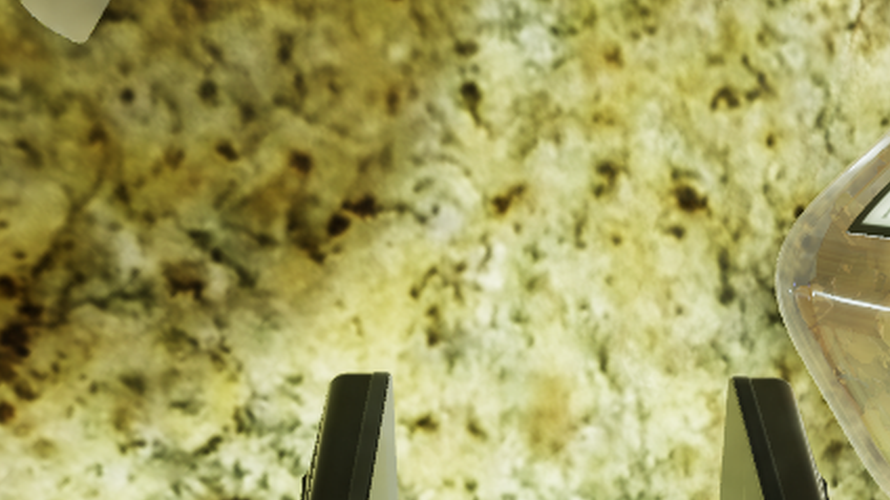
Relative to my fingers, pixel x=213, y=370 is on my left.
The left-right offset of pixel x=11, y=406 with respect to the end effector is twelve centimetres to the left.
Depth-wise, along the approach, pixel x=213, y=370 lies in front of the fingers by fourteen centimetres.
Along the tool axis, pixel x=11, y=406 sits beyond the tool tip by twelve centimetres.
